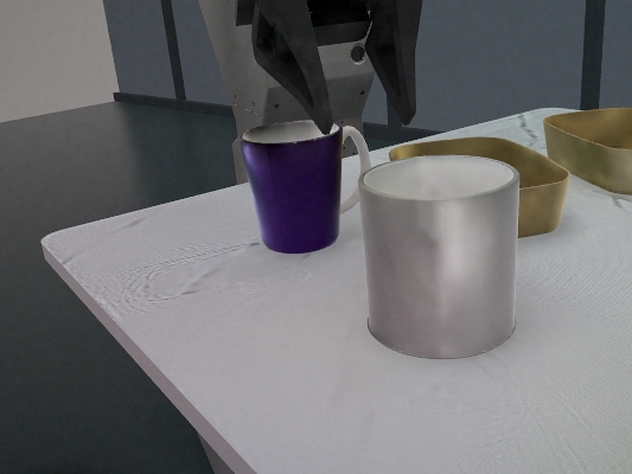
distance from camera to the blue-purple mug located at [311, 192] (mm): 489
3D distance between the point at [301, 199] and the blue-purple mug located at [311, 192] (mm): 9
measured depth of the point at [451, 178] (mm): 402
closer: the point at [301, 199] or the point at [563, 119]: point at [301, 199]
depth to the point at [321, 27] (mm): 399
